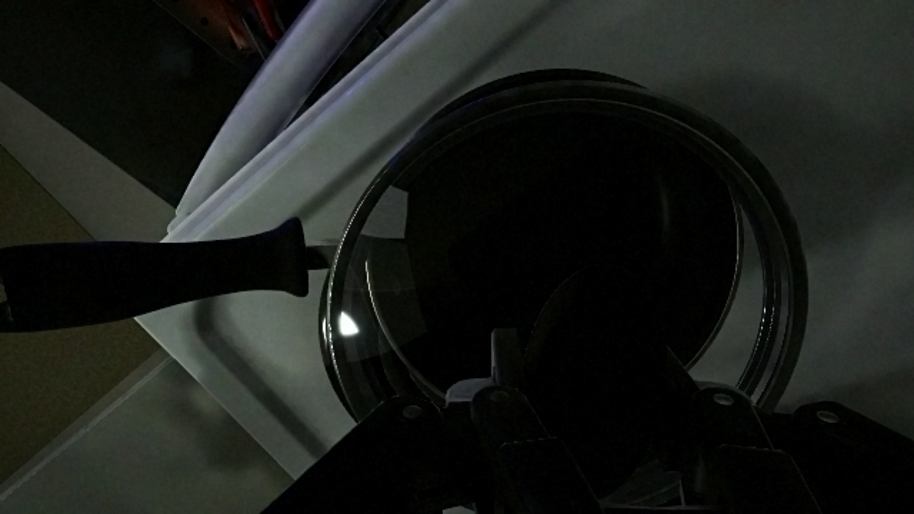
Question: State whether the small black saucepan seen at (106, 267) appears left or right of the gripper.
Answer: I'm going with left.

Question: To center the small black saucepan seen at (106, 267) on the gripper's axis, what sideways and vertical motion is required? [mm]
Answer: It's 161 mm left and 12 mm up.

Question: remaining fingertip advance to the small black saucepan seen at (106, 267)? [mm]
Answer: Looks like 43 mm.

